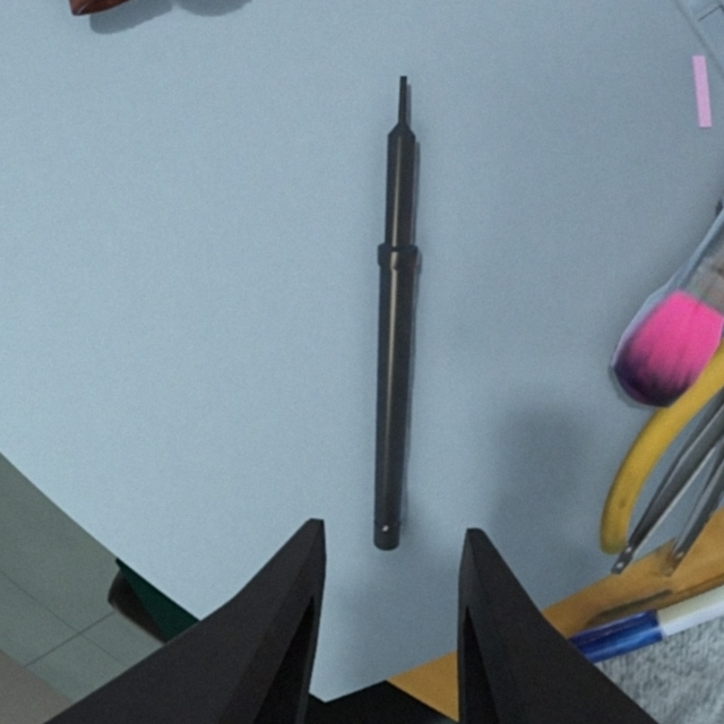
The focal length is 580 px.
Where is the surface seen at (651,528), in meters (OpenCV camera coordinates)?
(0.096, 0.055, 0.170)

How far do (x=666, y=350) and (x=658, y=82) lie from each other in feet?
0.21

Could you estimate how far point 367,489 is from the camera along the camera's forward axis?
0.575 ft

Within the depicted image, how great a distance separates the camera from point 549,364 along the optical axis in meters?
0.15

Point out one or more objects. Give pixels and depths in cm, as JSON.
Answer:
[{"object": "blue-capped white pen", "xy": [609, 641], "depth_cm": 18.9}, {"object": "steel tweezers", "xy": [701, 440], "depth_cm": 15.1}, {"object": "black handled brush", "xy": [651, 346], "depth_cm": 12.6}]

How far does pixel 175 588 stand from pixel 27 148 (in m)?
0.17

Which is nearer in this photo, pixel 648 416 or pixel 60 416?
pixel 648 416

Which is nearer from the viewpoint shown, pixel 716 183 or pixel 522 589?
pixel 522 589

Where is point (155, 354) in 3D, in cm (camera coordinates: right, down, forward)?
(-6.0, -0.2, 16.1)

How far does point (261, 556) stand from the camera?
0.19 m

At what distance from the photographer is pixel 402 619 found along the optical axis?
20.3 centimetres

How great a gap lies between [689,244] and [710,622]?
0.16 meters

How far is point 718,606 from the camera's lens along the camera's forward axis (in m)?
0.18

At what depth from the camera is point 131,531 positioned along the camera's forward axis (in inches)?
7.71

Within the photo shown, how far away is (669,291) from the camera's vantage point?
12.7 cm

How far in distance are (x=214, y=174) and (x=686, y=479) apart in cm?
16.3

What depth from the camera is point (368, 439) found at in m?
0.17

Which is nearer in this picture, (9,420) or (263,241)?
(263,241)
